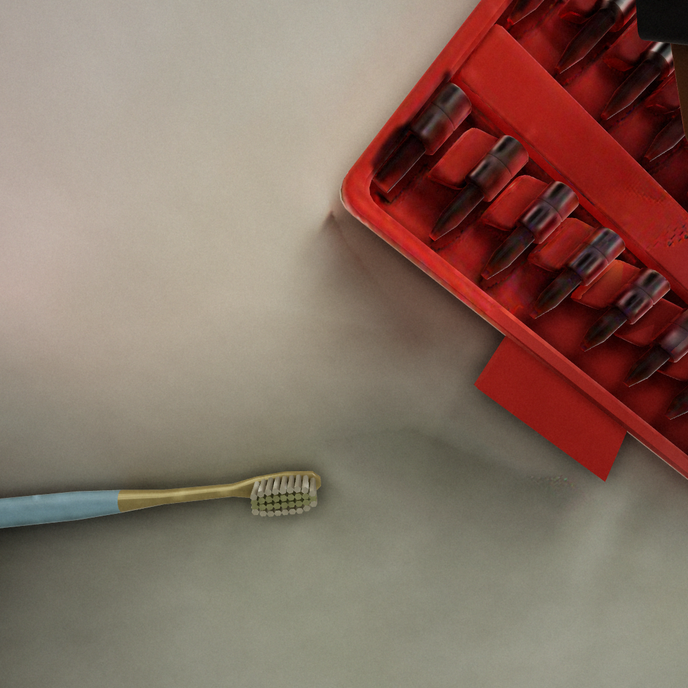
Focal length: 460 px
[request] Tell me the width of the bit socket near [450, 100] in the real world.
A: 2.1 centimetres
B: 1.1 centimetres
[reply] B
